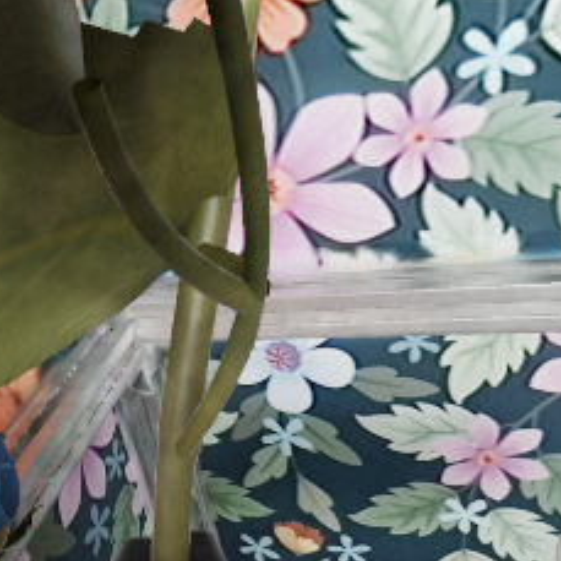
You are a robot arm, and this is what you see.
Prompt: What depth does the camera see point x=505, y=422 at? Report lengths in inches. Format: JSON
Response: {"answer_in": 18.2}

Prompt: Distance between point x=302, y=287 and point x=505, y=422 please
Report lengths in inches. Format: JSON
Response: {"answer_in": 6.2}

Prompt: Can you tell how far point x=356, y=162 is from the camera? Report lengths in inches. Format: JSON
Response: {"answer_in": 15.6}

